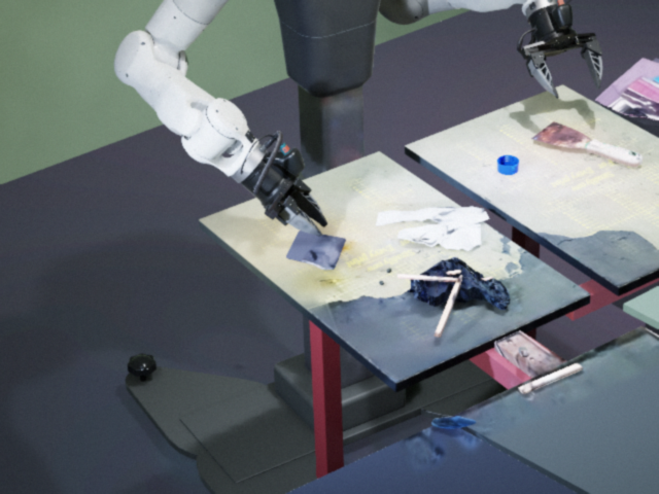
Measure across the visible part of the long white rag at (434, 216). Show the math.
True span ≈ 19.5 cm
Endpoints: (378, 216), (487, 216)
Span in the image = 487 - 378 = 109 px
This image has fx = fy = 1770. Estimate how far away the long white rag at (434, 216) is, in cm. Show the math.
Depth = focal length · true span / span in the image = 1770 · 19.5 / 109 = 316.7 cm
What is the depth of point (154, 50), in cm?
324.9
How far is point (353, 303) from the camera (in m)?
2.936
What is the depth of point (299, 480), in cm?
367.5
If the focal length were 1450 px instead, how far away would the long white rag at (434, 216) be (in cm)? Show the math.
Depth = focal length · true span / span in the image = 1450 · 19.5 / 109 = 259.4 cm
